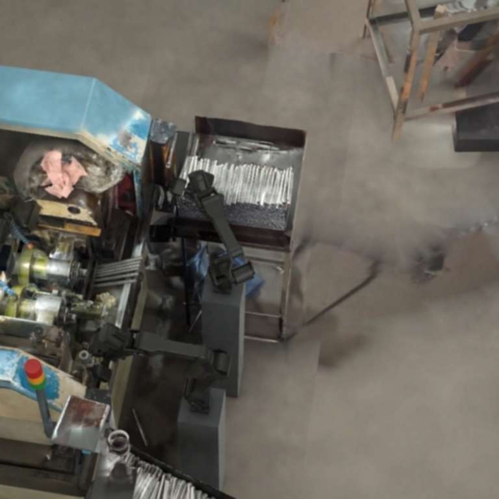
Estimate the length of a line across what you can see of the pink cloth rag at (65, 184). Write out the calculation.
Real size ≈ 12.2 cm
Opposite edges: (65, 161), (65, 197)
Size in pixels = 197 − 161 = 36 px
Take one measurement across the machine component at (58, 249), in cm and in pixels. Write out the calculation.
Real size ≈ 23.8 cm
Opposite edges: (52, 287), (63, 218)
Size in pixels = √((63 − 52)² + (287 − 218)²) = 70 px
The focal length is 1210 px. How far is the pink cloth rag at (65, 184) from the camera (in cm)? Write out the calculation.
Depth = focal length × real size / size in pixels = 1210 × 12.2 / 36 = 410.1 cm
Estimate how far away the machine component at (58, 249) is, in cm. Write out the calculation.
Depth = focal length × real size / size in pixels = 1210 × 23.8 / 70 = 411.4 cm
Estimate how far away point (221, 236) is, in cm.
394.2
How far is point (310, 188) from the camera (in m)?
5.537
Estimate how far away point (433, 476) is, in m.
4.876
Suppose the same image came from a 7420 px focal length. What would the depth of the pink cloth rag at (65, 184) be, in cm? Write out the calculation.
Depth = focal length × real size / size in pixels = 7420 × 12.2 / 36 = 2514.6 cm
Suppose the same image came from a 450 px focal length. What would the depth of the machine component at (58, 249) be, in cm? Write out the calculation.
Depth = focal length × real size / size in pixels = 450 × 23.8 / 70 = 153.0 cm
